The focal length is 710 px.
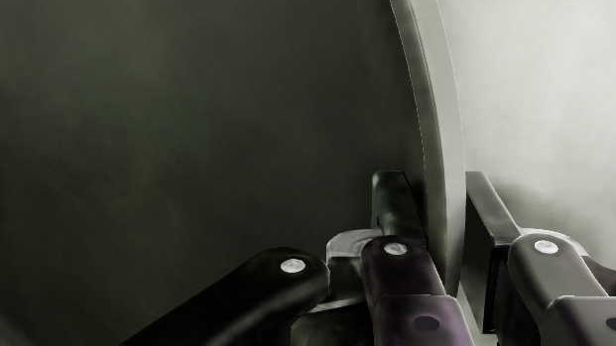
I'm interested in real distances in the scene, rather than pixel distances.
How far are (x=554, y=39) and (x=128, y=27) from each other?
11.6 centimetres

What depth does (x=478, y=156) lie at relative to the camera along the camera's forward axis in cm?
17.9

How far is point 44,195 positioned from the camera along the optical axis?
247 millimetres

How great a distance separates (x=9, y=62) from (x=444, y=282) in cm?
17.0

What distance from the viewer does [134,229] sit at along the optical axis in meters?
0.230

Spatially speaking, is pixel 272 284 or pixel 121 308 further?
pixel 121 308

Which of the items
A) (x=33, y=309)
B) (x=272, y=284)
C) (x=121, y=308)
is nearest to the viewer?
(x=272, y=284)

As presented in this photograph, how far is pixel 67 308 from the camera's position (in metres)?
0.262

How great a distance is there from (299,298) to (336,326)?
0.011 m

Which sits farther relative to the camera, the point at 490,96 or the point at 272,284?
the point at 490,96

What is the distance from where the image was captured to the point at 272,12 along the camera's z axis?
18.0cm

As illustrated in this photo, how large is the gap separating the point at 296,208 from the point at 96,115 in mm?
73

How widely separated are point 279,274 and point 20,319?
0.199m

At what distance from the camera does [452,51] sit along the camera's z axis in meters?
0.175

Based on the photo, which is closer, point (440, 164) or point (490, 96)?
point (440, 164)

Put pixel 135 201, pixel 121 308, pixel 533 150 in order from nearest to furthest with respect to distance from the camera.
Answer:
pixel 533 150 → pixel 135 201 → pixel 121 308

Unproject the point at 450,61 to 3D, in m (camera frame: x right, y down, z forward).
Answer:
(0.026, -0.020, 0.131)

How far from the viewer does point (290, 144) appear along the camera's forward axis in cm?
19.0

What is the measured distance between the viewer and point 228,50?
0.190 m

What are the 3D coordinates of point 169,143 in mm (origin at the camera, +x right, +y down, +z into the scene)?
(-41, -9, 211)

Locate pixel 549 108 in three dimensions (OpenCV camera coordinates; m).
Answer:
(0.056, -0.015, 0.168)

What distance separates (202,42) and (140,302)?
3.81 inches

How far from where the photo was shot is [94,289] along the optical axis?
0.250m
